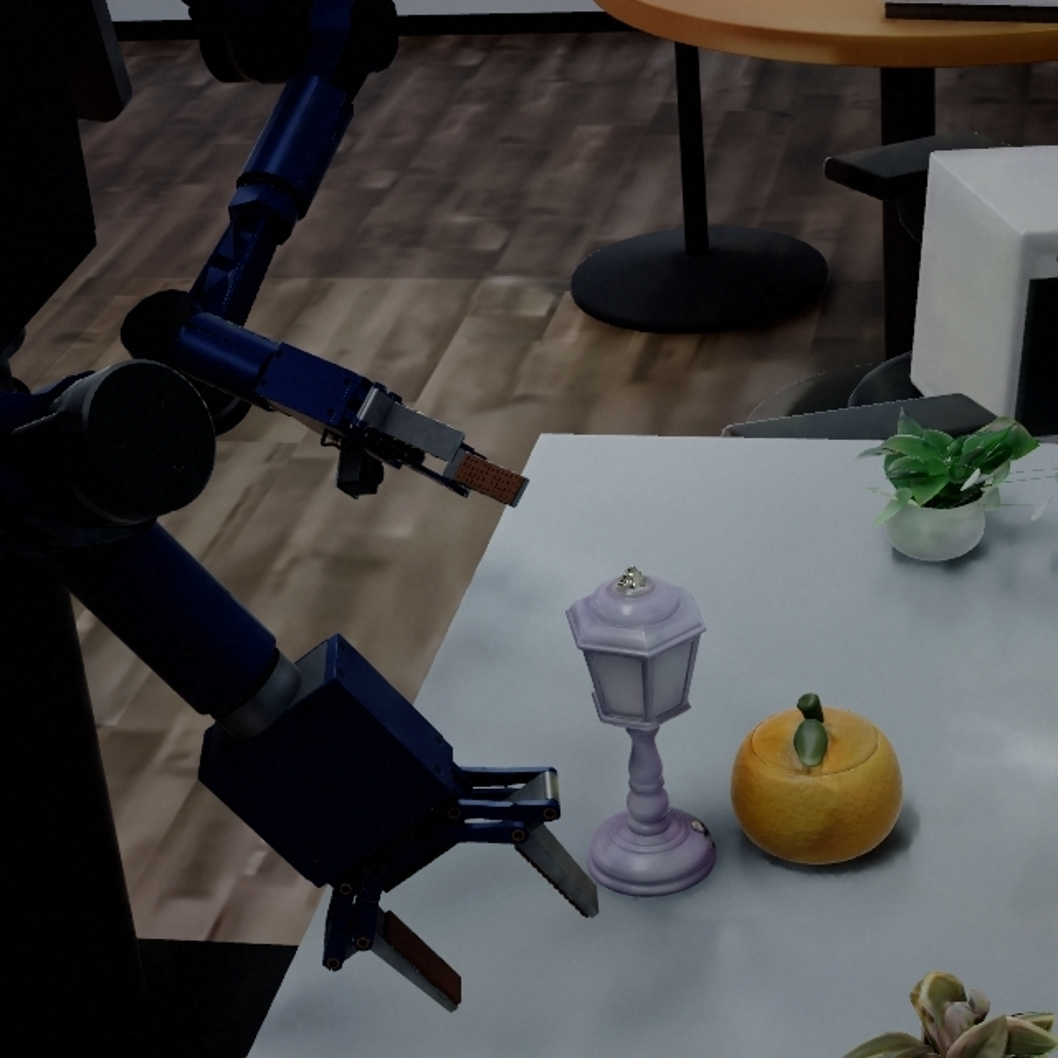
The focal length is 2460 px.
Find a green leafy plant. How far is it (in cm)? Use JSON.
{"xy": [933, 521], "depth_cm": 170.9}
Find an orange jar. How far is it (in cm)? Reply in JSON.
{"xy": [842, 800], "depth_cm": 139.5}
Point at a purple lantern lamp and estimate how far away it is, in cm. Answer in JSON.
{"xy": [624, 622], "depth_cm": 134.3}
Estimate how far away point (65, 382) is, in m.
0.995
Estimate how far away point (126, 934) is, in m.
1.732
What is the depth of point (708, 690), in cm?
160.5
